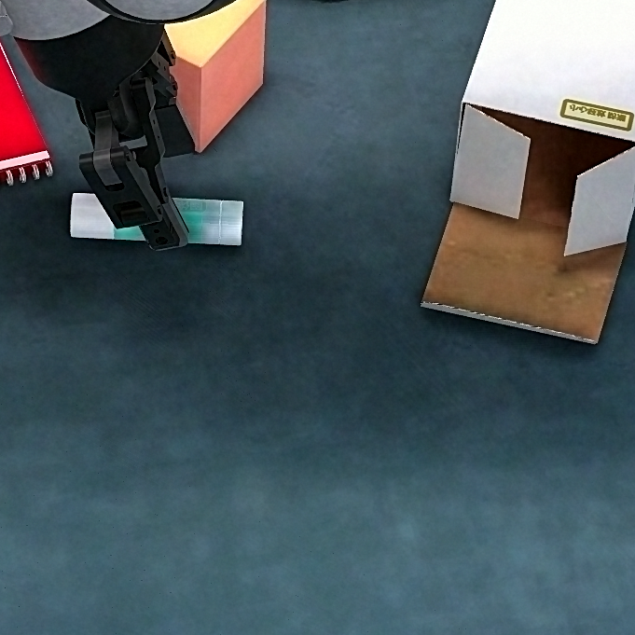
Estimate depth: the white cardboard box at (518, 176).
=> 1.59 meters
Could you estimate how far the spot at pixel (591, 393) is from the camera?
=> 1.55 meters
Measure the white cardboard box at (518, 176) to the spot at pixel (557, 63), straight line.
=> 0.07 meters
Given 0.6 meters, is the spot at pixel (625, 481) nearer the camera than that?
=> no
Kindly provide the distance between the spot at pixel (625, 481) and the spot at pixel (102, 547).
=> 0.27 meters
Looking at this photo, what's the depth of the spot at pixel (333, 466)?
=> 1.51 meters
